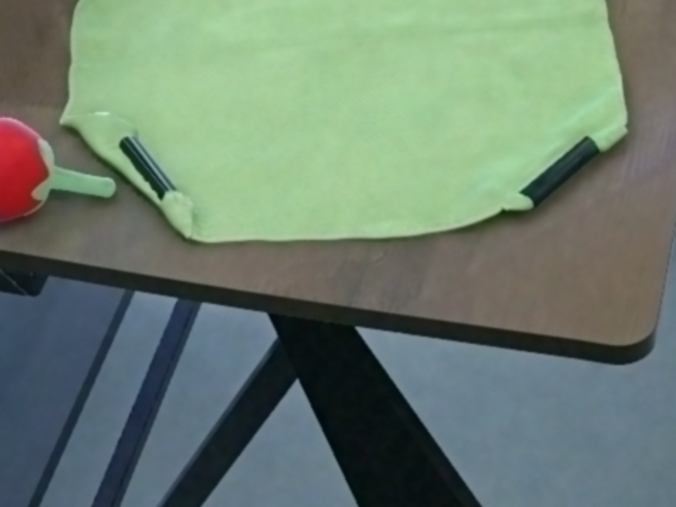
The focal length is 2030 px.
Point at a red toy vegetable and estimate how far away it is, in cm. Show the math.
Pixel: (6, 159)
Endpoints: (20, 122), (39, 206)
Size in the image = sqrt((39 - 20)^2 + (206 - 122)^2) = 86 px
Real size ≈ 4.5 cm
Depth = focal length * real size / size in the image = 2030 * 4.5 / 86 = 106.2 cm
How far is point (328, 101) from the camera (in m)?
1.084
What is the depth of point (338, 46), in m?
1.114
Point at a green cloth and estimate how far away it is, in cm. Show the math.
Pixel: (289, 73)
Endpoints: (68, 85), (611, 33)
Size in the image = sqrt((611 - 68)^2 + (85 - 33)^2) = 545 px
Real size ≈ 29.4 cm
Depth = focal length * real size / size in the image = 2030 * 29.4 / 545 = 109.5 cm
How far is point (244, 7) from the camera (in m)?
1.152
